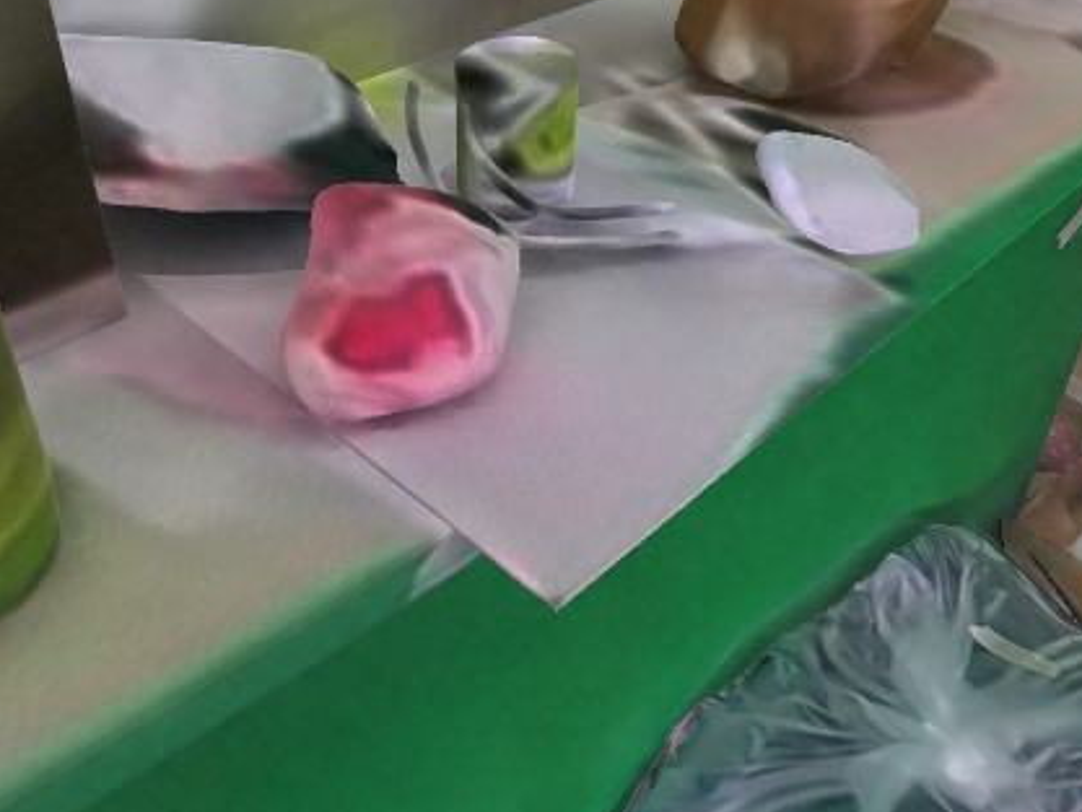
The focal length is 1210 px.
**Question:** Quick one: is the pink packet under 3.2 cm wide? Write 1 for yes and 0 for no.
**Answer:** 0

